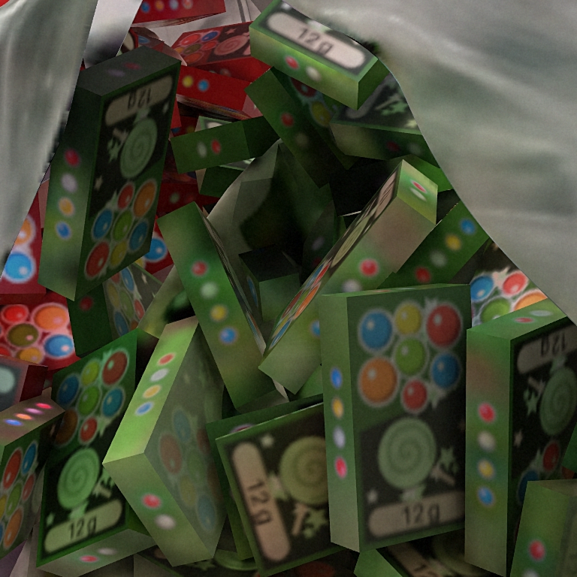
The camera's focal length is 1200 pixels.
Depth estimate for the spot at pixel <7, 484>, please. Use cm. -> 39.4
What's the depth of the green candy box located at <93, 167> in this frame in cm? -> 38.1
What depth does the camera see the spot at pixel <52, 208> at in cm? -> 39.4
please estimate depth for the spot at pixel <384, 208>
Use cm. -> 38.1
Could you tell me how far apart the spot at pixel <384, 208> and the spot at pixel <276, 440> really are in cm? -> 8.2
